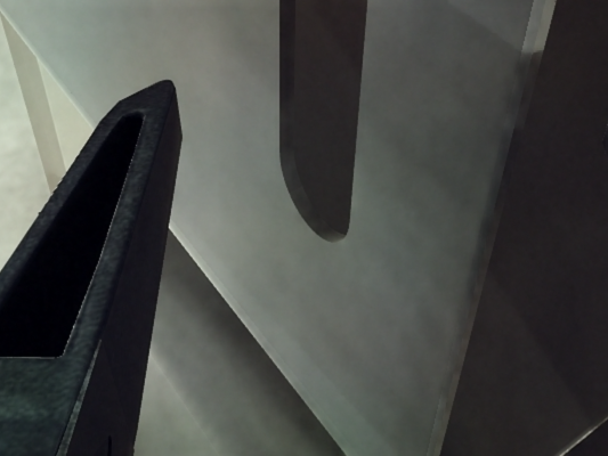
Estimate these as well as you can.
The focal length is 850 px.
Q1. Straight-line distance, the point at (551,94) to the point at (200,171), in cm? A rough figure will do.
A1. Roughly 18 cm.

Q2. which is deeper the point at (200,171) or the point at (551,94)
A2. The point at (551,94).

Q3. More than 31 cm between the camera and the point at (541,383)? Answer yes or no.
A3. No.

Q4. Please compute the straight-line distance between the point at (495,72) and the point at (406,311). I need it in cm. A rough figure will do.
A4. Roughly 5 cm.

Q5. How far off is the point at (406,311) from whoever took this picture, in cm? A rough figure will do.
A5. Roughly 14 cm.

